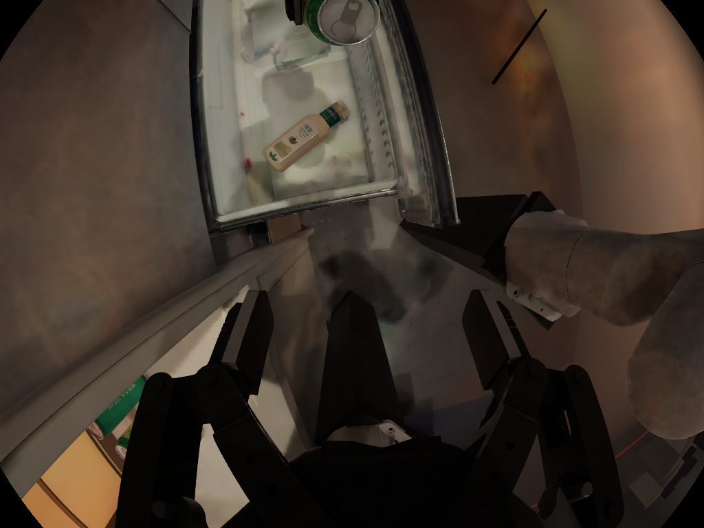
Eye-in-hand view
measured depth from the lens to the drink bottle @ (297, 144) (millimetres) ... 521
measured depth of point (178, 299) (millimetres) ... 274
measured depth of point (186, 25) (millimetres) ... 281
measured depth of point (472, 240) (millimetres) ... 503
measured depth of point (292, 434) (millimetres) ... 441
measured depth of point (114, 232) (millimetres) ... 183
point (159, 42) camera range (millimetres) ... 225
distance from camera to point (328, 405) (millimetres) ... 585
